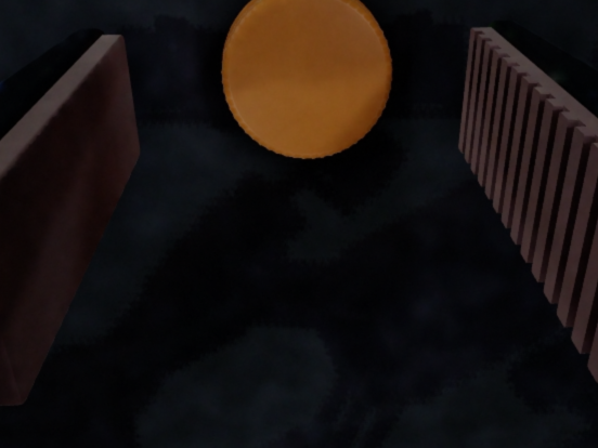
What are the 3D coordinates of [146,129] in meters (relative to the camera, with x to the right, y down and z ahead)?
(-0.031, -0.019, 0.136)

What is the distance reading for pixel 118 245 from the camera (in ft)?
0.47

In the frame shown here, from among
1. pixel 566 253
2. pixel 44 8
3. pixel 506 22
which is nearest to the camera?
pixel 566 253

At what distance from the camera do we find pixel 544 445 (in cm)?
16.4

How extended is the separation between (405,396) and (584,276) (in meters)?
0.10

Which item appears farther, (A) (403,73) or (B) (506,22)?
(A) (403,73)

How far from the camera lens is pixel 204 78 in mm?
133

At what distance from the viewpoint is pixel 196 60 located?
13.2 centimetres

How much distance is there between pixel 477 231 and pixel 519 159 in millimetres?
66

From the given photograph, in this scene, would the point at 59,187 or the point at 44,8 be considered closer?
the point at 59,187

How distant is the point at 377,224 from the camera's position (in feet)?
0.47

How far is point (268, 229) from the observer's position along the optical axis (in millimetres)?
144

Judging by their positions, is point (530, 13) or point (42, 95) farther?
point (530, 13)

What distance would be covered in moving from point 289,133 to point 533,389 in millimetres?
88

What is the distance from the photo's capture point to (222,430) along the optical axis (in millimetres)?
160

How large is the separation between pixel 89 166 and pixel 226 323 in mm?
77

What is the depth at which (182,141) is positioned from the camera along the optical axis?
13.7 centimetres

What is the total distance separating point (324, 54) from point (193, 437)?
0.10 meters

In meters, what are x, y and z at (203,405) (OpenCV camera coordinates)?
(-0.022, 0.042, 0.158)

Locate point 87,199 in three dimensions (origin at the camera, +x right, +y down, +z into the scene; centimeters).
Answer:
(-2.5, -0.3, 8.0)

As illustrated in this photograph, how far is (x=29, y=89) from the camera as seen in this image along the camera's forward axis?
0.07m

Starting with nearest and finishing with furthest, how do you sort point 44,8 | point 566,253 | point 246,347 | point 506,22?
point 566,253 → point 506,22 → point 44,8 → point 246,347

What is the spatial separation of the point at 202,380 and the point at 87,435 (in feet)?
0.10
